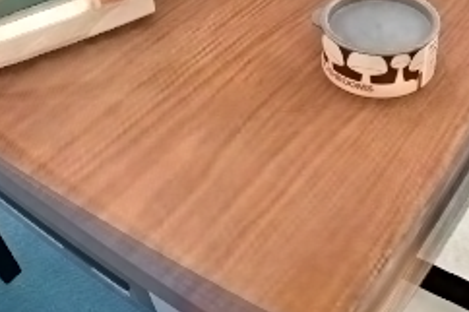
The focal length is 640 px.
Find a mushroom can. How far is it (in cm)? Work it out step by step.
Pixel: (378, 70)
Edge pixels: (321, 62), (433, 68)
Size in the image = sqrt((433 - 321)^2 + (68 - 62)^2) = 112 px
Real size ≈ 6.2 cm
Depth = focal length * real size / size in the image = 640 * 6.2 / 112 = 35.4 cm
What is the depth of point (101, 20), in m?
0.39
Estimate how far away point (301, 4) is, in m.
0.42
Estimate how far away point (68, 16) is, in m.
0.38
